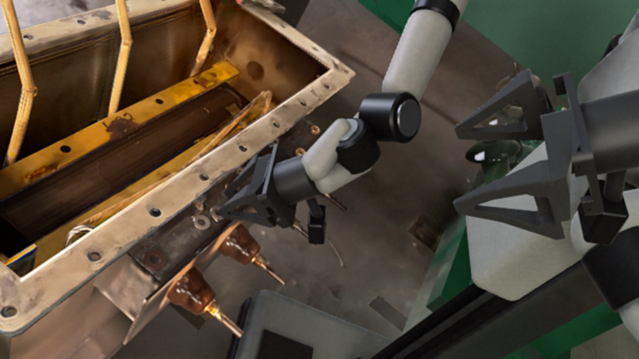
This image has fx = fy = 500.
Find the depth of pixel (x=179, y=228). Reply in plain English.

Estimated at 66.5 cm.

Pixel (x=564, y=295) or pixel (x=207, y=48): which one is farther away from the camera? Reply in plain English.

I'd go with pixel (x=207, y=48).

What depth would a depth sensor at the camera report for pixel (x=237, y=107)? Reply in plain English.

It's about 101.9 cm away.

